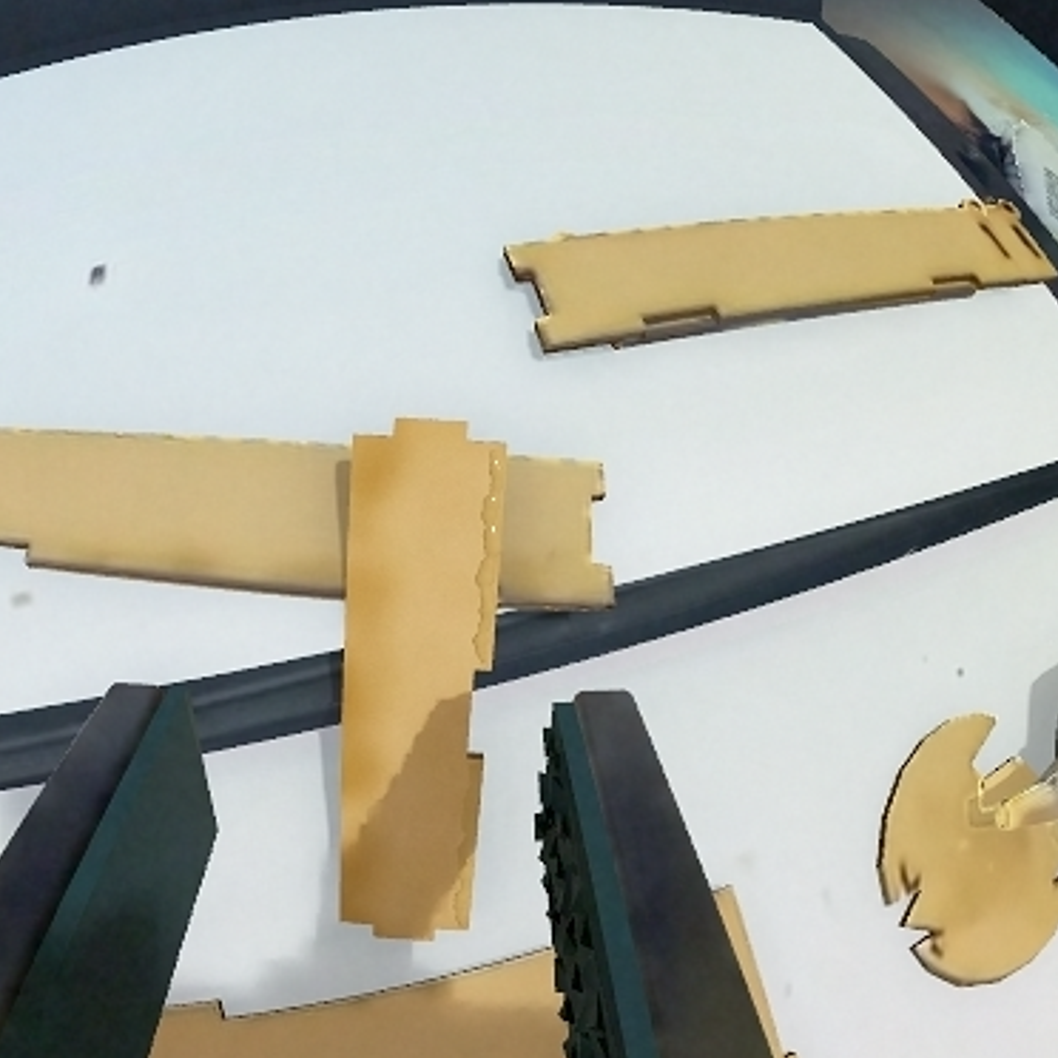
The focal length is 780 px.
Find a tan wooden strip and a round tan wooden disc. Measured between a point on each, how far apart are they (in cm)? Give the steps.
Tan wooden strip: at (399, 530), depth ≈ 10.7 cm
Round tan wooden disc: at (934, 809), depth ≈ 12.2 cm
Difference in the image plane ≈ 11.4 cm
Depth difference = 12.2 - 10.7 = 1.5 cm
Distance = sqrt(difference in the image plane^2 + depth difference^2) = sqrt(11.4^2 + 1.5^2) = 11.5 cm
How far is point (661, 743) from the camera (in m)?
0.132
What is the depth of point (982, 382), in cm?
13.6
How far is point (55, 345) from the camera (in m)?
0.134
